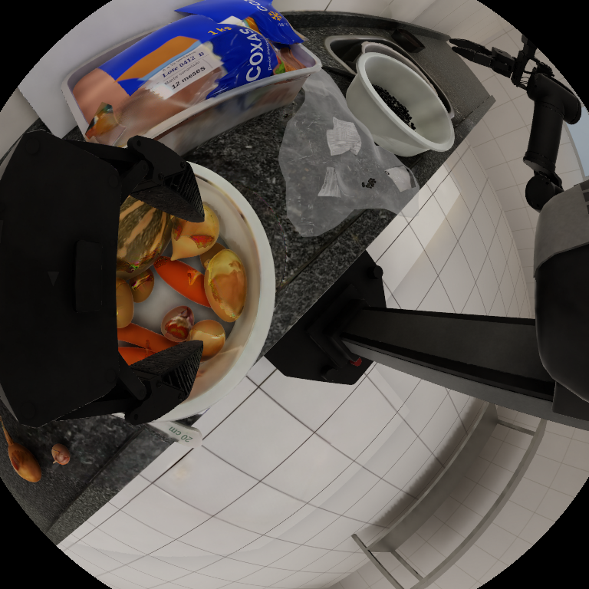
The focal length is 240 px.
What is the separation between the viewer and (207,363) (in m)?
0.260

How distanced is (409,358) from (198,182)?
1.664 ft

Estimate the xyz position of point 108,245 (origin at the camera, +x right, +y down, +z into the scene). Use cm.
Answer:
(-6.2, -1.6, 6.2)

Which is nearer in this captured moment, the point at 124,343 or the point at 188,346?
the point at 188,346

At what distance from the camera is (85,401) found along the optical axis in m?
0.049

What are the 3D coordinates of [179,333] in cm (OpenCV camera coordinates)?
(-12.4, 4.2, 23.4)

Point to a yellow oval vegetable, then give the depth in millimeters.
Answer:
(230, 275), 228 millimeters

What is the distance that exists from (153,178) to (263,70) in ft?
0.777

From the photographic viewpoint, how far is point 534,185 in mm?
260

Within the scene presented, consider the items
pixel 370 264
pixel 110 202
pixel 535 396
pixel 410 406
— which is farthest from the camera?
pixel 410 406

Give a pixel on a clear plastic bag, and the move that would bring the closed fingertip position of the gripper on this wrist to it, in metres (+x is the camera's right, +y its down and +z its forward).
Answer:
[328, 149], offset (0.126, -0.211, 0.123)

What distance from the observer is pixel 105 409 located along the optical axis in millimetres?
71

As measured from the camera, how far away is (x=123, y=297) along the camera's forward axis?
205 millimetres

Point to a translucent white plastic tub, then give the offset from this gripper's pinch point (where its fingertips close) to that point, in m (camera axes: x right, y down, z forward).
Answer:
[211, 125], offset (-0.033, -0.207, 0.046)

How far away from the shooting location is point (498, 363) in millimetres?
284

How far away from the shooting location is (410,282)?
4.599 feet

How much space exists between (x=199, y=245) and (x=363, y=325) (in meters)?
0.591

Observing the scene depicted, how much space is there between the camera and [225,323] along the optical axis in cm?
28.2

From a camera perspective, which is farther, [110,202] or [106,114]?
[106,114]

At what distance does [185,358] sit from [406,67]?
64.5 cm
